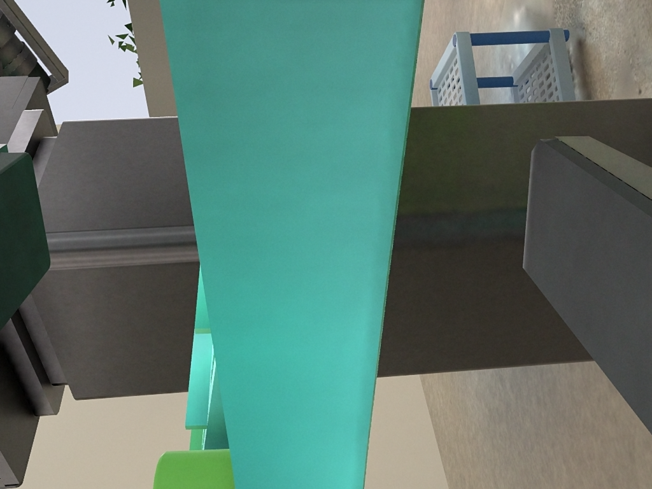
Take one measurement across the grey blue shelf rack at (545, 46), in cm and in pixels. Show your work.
Physical span ≈ 25.1 cm
Opposite edges: (434, 69), (569, 64)
Apparent span = √((569 - 434)² + (69 - 64)²) = 135 px
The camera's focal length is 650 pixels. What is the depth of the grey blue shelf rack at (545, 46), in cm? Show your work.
Distance = focal length × physical span / apparent span = 650 × 25.1 / 135 = 120.9 cm
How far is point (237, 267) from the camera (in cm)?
7.8
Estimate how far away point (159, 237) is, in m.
0.40
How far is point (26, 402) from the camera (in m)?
0.47
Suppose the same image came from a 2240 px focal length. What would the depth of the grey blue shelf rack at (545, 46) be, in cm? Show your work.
Distance = focal length × physical span / apparent span = 2240 × 25.1 / 135 = 416.5 cm
